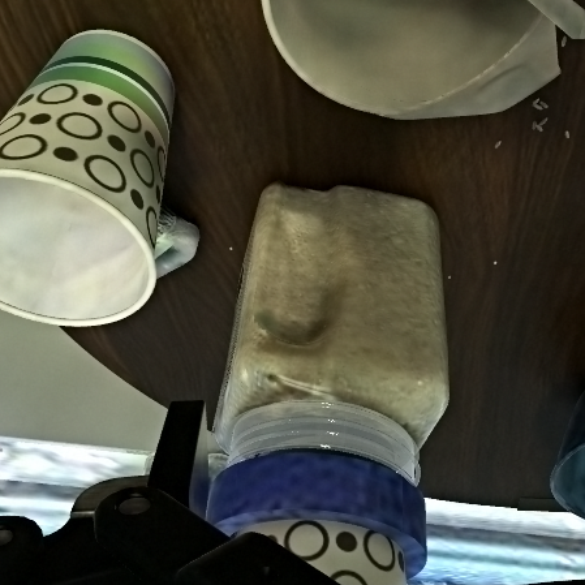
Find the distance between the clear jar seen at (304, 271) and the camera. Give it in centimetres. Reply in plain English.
I'd estimate 36.0 centimetres.
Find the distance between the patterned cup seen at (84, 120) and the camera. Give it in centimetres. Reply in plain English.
I'd estimate 27.9 centimetres.
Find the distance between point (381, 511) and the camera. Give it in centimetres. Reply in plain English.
I'd estimate 29.7 centimetres.
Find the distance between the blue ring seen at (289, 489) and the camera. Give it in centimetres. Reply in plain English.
I'd estimate 29.6 centimetres.
